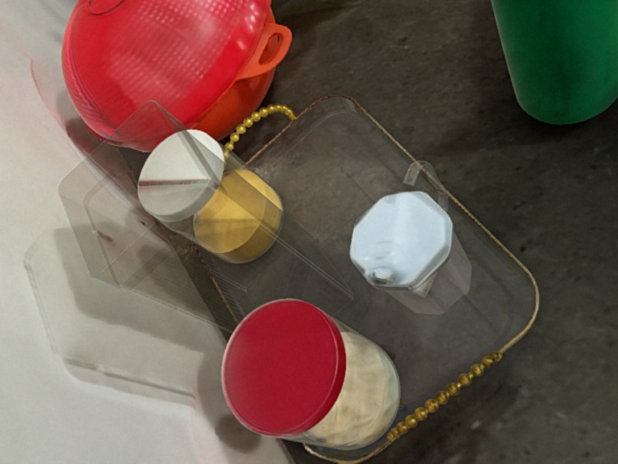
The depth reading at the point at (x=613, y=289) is four hundred seventy-five millimetres.
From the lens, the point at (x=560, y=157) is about five hundred thirty-nine millimetres away.
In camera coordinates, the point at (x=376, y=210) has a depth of four hundred seventy-eight millimetres.
